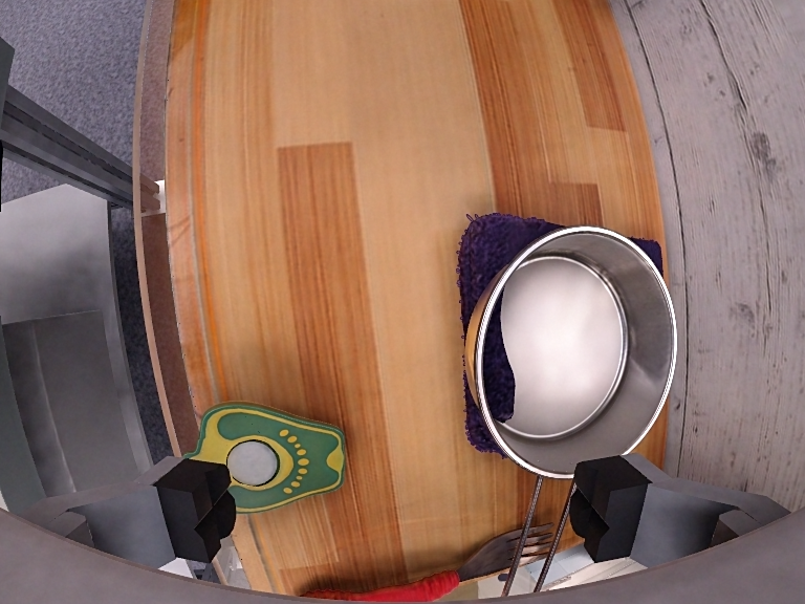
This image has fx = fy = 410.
Tell me the along-axis distance from the gripper's tips to the silver metal vessel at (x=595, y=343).
Approx. 91 mm.
How far left/right must the TCP travel to sit in line with the silver metal vessel?
Just about 87 mm right.
How far left/right must the TCP travel to sit in line with the green toy?
57 mm left or so.
Give the two-axis move, ignoring depth, that centers the gripper on the point at (x=644, y=292).
The move is 105 mm right and 43 mm up.
